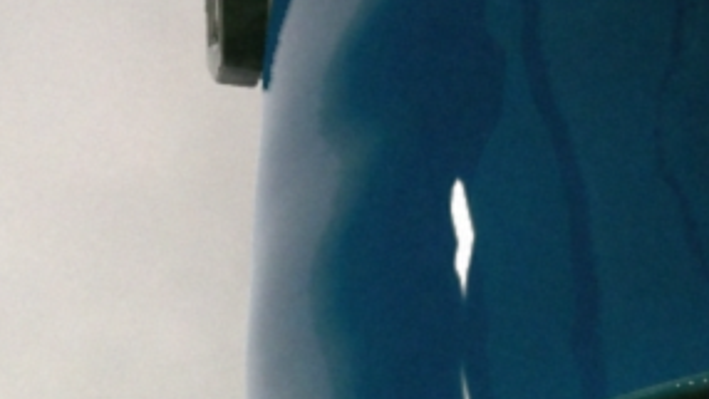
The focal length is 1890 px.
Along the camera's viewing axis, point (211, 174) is 598mm out.
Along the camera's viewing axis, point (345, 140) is 148mm out.
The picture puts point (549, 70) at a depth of 135mm.
